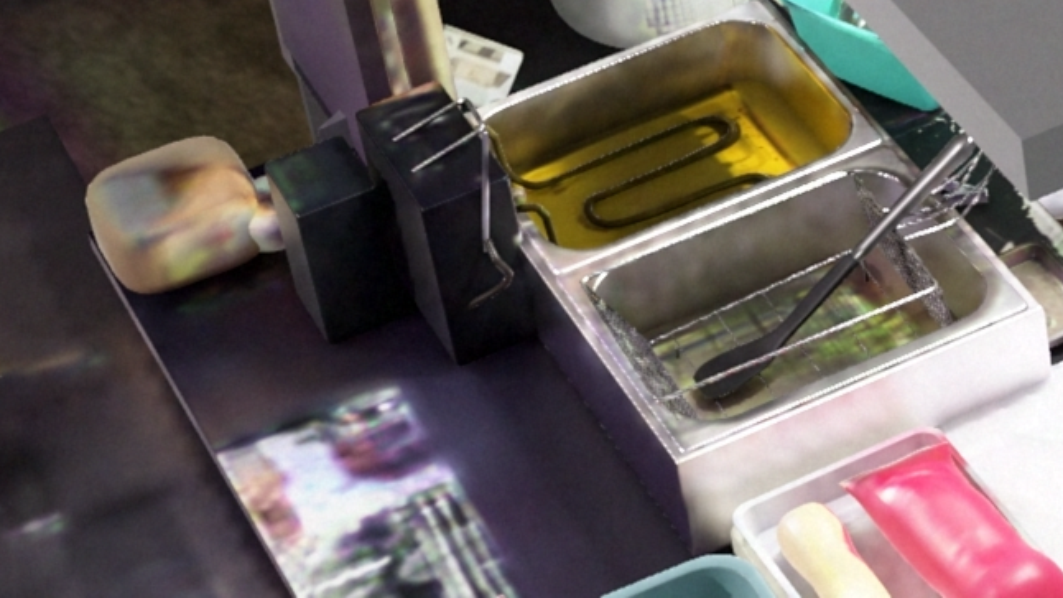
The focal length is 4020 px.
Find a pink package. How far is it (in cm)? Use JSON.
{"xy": [983, 544], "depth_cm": 330.2}
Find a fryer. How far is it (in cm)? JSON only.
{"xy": [479, 257], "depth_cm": 369.6}
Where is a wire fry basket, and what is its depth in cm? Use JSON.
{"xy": [670, 401], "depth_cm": 351.1}
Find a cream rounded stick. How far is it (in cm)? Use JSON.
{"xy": [826, 549], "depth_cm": 337.0}
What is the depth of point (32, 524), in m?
3.719
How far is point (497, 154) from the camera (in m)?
3.838
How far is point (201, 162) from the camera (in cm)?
391.3
